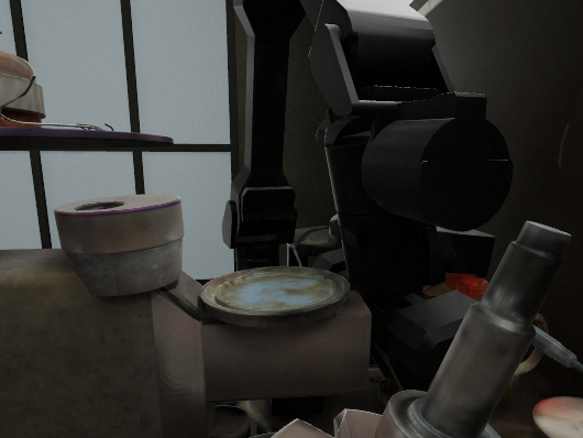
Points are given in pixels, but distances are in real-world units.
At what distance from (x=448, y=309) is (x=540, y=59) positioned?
18.51 inches

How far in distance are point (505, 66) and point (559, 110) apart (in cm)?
17.6

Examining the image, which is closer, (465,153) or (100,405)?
(465,153)

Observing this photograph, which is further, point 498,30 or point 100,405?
point 498,30

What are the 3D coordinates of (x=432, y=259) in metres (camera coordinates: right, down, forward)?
(0.098, 0.028, 0.316)

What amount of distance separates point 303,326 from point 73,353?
0.411 ft

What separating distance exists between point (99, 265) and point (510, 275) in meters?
0.198

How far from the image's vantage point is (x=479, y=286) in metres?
0.336

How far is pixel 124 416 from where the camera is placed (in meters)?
0.263

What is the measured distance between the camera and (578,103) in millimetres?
510

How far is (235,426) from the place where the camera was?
0.313 metres

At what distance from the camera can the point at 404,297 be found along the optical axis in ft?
1.025

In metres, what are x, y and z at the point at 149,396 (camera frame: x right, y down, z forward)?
(-0.080, 0.101, 0.264)

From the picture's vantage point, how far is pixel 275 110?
21.08 inches

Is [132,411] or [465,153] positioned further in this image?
[132,411]

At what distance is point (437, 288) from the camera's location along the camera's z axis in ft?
1.283

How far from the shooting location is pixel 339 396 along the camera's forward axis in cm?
37.5
